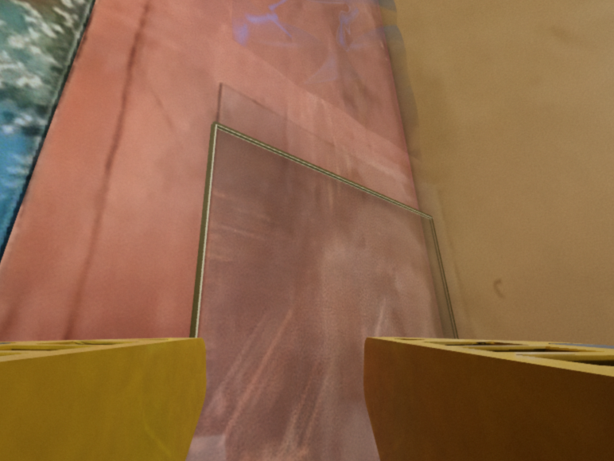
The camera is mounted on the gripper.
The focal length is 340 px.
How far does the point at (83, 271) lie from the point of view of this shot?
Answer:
Its depth is about 11.0 centimeters.
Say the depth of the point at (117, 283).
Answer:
Approximately 11.6 centimeters.
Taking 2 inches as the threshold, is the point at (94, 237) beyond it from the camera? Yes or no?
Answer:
Yes
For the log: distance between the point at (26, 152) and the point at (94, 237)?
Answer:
Around 4.0 centimeters, point to point.
